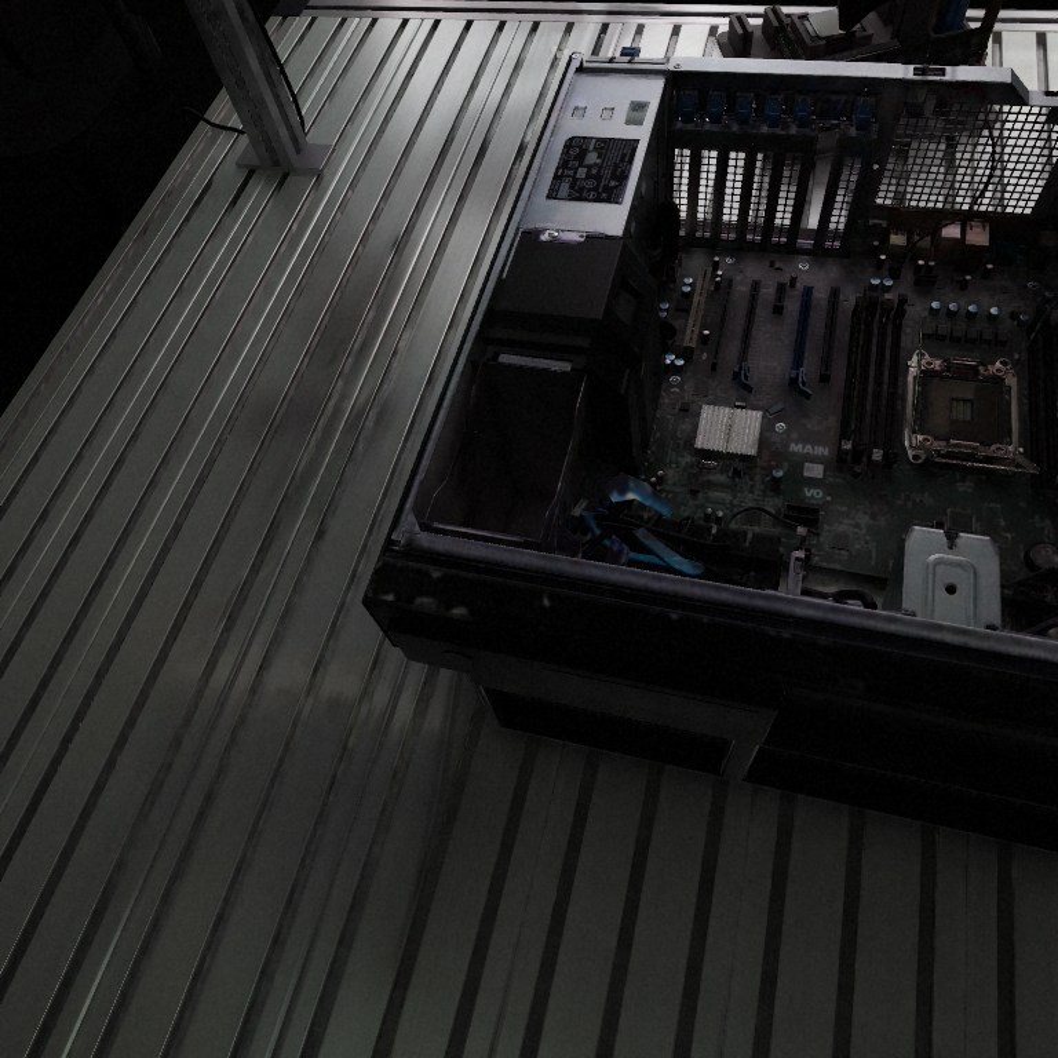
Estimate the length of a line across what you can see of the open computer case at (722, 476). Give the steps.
Real span ≈ 49.3 cm
Opposite edges: (706, 774), (745, 58)
Apparent span = sqrt((745 - 706)^2 + (774 - 58)^2) = 717 px
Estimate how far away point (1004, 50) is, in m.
0.812
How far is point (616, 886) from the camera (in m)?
0.486
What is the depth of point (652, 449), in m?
0.604
